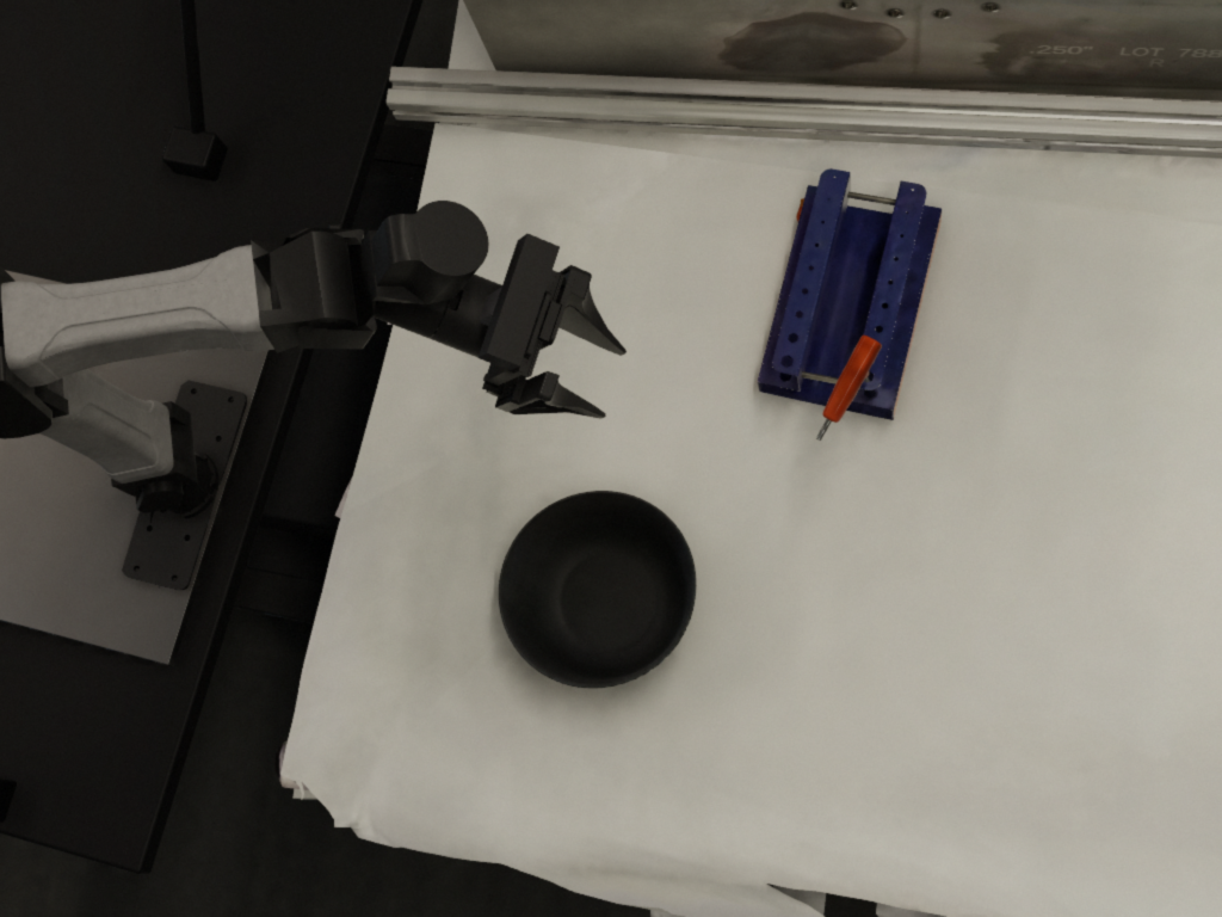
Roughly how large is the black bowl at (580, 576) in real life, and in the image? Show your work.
Real span ≈ 16.9 cm
Edge pixels: (498, 589), (695, 589)
Span in pixels = 695 − 498 = 197 px
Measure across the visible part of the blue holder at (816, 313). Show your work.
Real span ≈ 12.3 cm
Edge pixels: (785, 275), (921, 307)
Span in pixels = √((921 − 785)² + (307 − 275)²) = 140 px
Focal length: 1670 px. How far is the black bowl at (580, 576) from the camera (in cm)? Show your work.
Depth = focal length × real span / span in pixels = 1670 × 16.9 / 197 = 143.3 cm
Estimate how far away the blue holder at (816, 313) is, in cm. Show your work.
Depth = focal length × real span / span in pixels = 1670 × 12.3 / 140 = 146.7 cm
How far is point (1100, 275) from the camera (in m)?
1.48
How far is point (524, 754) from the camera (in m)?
1.42
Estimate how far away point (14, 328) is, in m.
1.17
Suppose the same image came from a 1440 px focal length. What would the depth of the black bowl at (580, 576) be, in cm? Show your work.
Depth = focal length × real span / span in pixels = 1440 × 16.9 / 197 = 123.5 cm
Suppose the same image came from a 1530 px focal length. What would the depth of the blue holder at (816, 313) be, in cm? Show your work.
Depth = focal length × real span / span in pixels = 1530 × 12.3 / 140 = 134.4 cm
